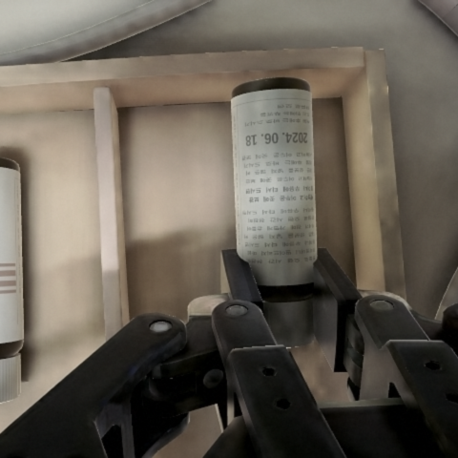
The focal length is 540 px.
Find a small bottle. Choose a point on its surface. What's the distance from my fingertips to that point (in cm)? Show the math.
Where the fingertips would meet: at (271, 275), depth ≈ 17.3 cm
Small bottle: at (260, 184), depth ≈ 15.3 cm
Ahead = object depth - fingertip depth = 15.3 - 17.3 = -2.0 cm
Right of the fingertips ≈ -0.7 cm
Down from the fingertips ≈ -2.8 cm
Distance = √(ahead² + right² + down²) = √((-2.0)² + (-0.7)² + (-2.8)²) = 3.5 cm
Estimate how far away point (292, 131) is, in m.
0.152
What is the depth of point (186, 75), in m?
0.170
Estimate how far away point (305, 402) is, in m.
0.090
